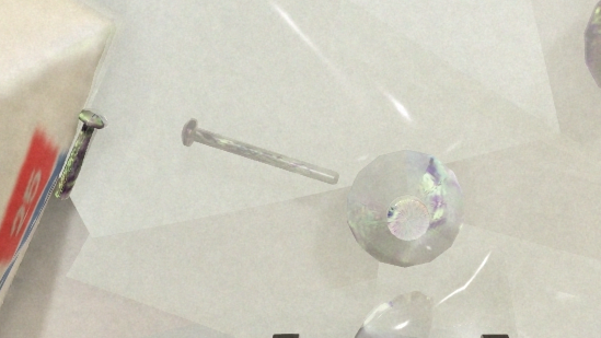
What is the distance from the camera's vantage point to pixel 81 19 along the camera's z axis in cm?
13.4

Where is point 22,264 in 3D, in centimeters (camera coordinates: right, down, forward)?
(-8.0, 2.8, 17.7)

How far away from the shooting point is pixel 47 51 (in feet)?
0.380

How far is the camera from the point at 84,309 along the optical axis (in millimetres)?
182

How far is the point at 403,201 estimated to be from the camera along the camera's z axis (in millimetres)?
119

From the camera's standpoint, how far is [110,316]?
0.598 ft

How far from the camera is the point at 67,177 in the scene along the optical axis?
0.504 feet

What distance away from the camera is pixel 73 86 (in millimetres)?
133

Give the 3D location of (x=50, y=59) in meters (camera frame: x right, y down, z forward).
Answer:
(-0.046, -0.020, 0.117)

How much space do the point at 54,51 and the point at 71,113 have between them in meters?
0.023

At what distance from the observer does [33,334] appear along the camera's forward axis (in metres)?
0.187

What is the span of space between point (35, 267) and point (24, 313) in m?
0.018

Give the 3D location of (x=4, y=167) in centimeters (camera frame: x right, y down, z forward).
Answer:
(-5.2, 0.0, 11.2)

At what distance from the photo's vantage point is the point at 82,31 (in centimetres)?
13.0

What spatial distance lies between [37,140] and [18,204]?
1.3 centimetres
